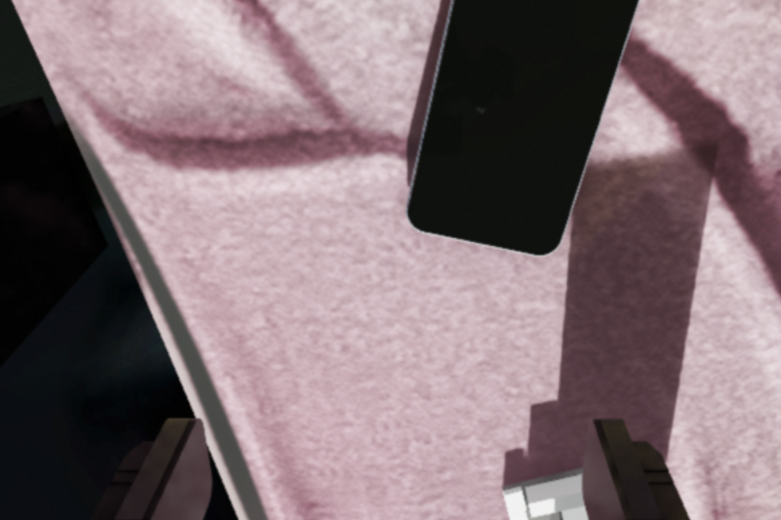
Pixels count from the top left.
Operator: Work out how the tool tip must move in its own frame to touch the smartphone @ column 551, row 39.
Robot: right: 5.6 cm, up: 6.4 cm and forward: 18.6 cm
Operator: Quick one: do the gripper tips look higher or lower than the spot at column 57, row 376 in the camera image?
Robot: lower
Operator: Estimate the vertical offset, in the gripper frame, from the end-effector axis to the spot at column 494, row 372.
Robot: down: 9.5 cm
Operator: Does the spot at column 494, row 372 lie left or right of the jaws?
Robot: right
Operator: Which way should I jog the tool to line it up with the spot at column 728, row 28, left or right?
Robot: right
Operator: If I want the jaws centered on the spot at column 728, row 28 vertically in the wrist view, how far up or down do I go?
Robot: up: 6.7 cm
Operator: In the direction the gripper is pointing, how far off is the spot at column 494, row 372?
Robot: approximately 19.9 cm
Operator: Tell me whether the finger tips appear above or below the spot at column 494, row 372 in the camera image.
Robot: below
